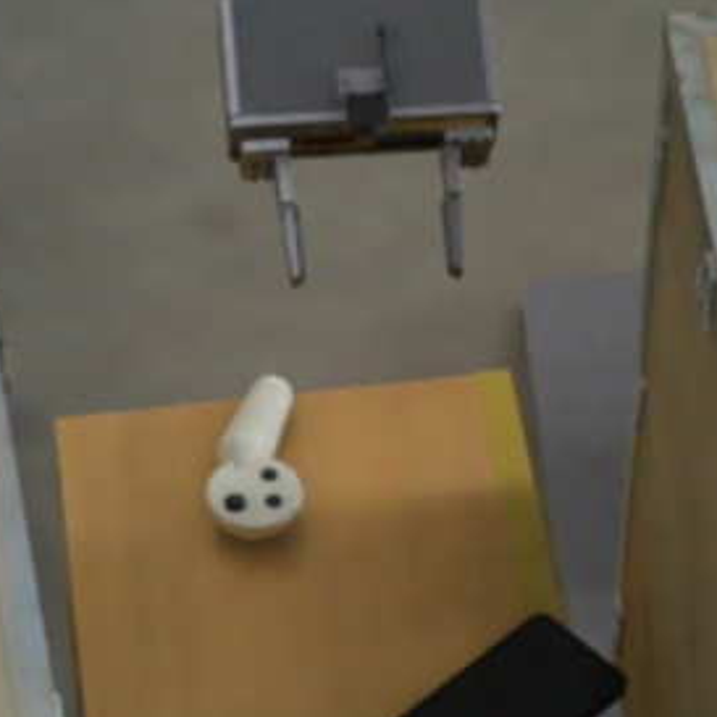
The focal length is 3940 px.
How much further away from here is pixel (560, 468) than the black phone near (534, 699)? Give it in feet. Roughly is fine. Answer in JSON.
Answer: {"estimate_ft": 2}
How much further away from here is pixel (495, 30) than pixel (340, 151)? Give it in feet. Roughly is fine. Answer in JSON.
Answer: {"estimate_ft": 4}
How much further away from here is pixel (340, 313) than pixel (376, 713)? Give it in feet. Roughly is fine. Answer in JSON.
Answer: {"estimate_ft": 2}
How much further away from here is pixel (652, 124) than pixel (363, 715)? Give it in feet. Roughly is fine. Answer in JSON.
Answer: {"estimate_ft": 3}
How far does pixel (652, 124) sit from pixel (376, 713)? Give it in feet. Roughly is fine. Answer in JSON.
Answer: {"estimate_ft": 3}
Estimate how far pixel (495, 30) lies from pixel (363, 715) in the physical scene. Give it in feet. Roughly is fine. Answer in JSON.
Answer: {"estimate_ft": 4}
